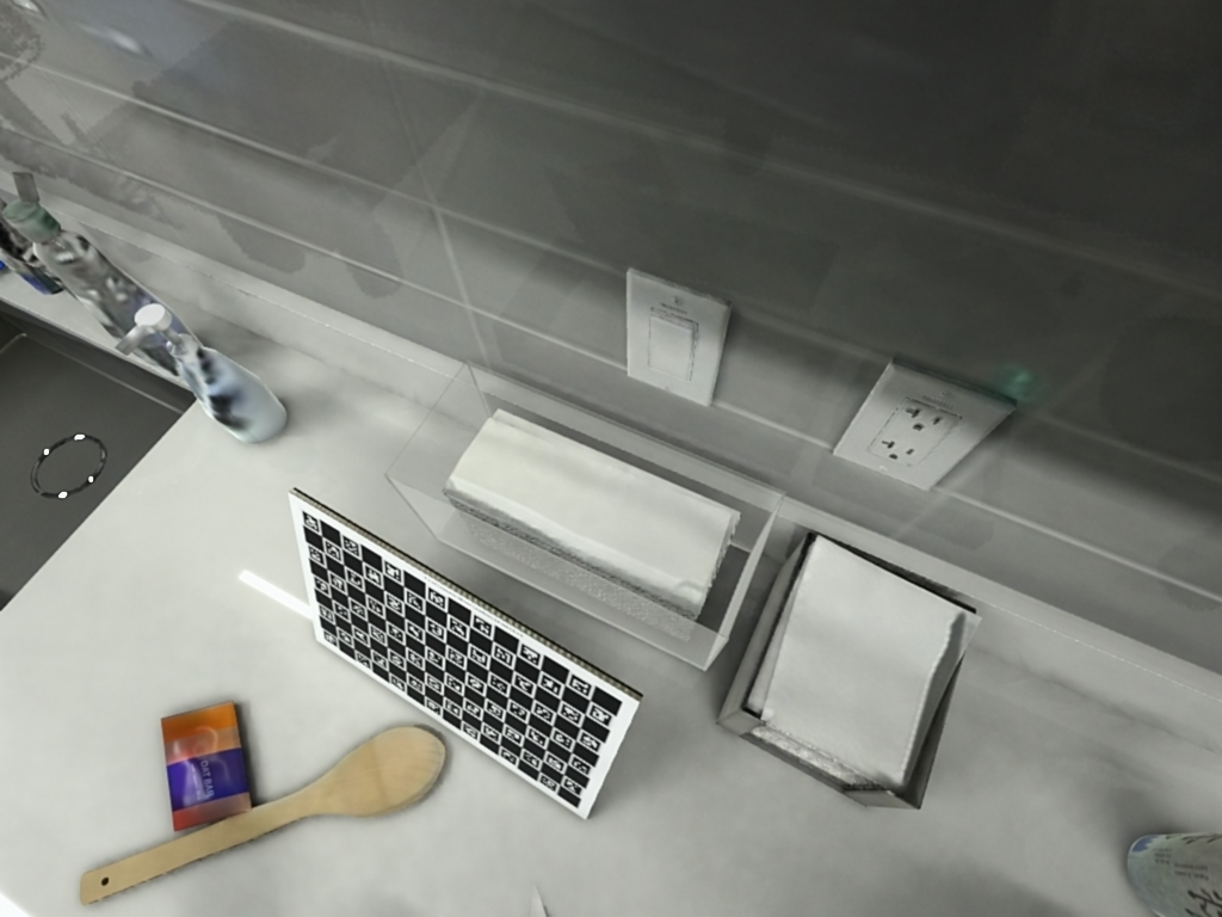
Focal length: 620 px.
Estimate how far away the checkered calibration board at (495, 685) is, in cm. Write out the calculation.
Physical size ≈ 30.6 cm
Edges: (303, 571), (615, 757)
Apparent size = sqrt((615 - 303)^2 + (757 - 571)^2) = 363 px
Distance from the camera = focal length * physical size / apparent size = 620 * 30.6 / 363 = 52.3 cm
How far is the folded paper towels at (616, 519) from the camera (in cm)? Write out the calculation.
Physical size ≈ 23.7 cm
Edges: (464, 453), (715, 563)
Apparent size = sqrt((715 - 464)^2 + (563 - 453)^2) = 274 px
Distance from the camera = focal length * physical size / apparent size = 620 * 23.7 / 274 = 53.6 cm
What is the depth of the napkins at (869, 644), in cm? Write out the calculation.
Physical size ≈ 14.9 cm
Edges: (822, 753), (899, 578)
Apparent size = sqrt((899 - 822)^2 + (753 - 578)^2) = 191 px
Distance from the camera = focal length * physical size / apparent size = 620 * 14.9 / 191 = 48.4 cm
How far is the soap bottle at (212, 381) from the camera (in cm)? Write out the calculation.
Physical size ≈ 18.6 cm
Edges: (136, 325), (280, 431)
Apparent size = sqrt((280 - 136)^2 + (431 - 325)^2) = 179 px
Distance from the camera = focal length * physical size / apparent size = 620 * 18.6 / 179 = 64.4 cm
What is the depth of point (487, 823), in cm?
53.1
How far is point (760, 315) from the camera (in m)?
0.38
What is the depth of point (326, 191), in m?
0.48
